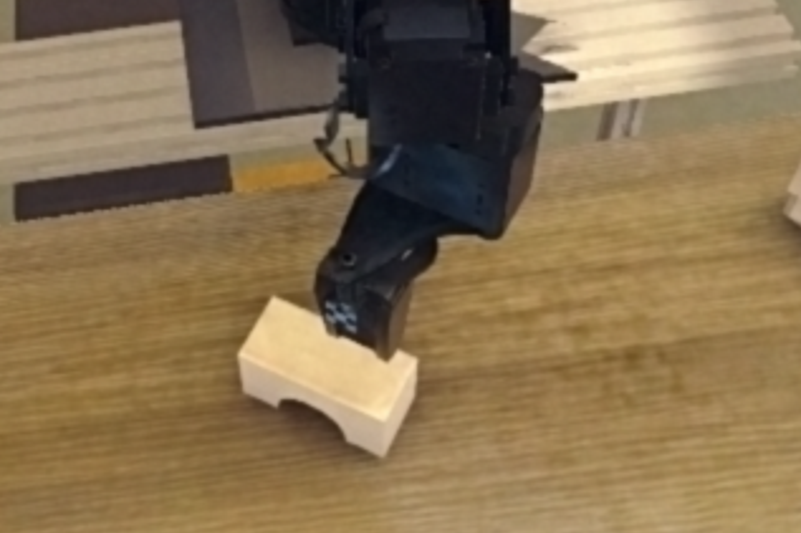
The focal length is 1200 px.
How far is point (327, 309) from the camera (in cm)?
38.2
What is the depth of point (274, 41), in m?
0.596
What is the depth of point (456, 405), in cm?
47.3
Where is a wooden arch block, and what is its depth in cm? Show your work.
Position in the image: (349, 382)
Edges: (247, 338), (406, 410)
Apparent span = sqrt((406 - 247)^2 + (410 - 338)^2) = 175 px
True span: about 6.6 cm
Distance from the camera = focal length * true span / apparent span = 1200 * 6.6 / 175 = 45.3 cm
